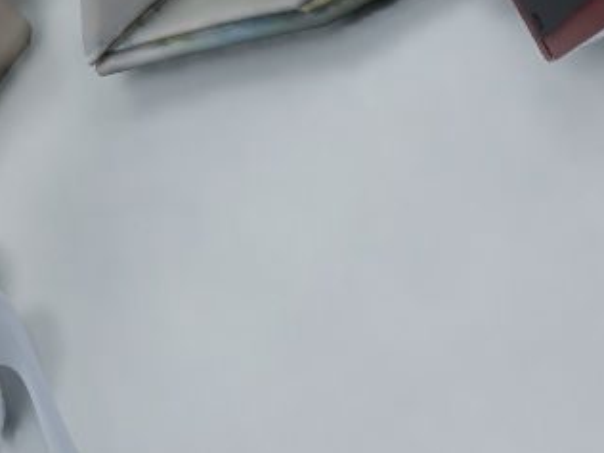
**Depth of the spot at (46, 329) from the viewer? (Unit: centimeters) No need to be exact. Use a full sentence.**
The z-distance from the camera to the spot at (46, 329) is 24 centimeters.

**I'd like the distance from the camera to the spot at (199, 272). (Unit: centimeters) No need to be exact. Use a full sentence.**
From the viewpoint of this photo, the spot at (199, 272) is 22 centimeters away.

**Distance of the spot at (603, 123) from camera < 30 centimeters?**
Yes.

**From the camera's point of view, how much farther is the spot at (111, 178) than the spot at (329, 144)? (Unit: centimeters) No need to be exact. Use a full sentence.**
The distance from the camera to the spot at (111, 178) exceeds that to the spot at (329, 144) by 4 centimeters.

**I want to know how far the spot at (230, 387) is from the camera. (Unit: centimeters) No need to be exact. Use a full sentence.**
The estimated depth of the spot at (230, 387) from the camera is 20 centimeters.

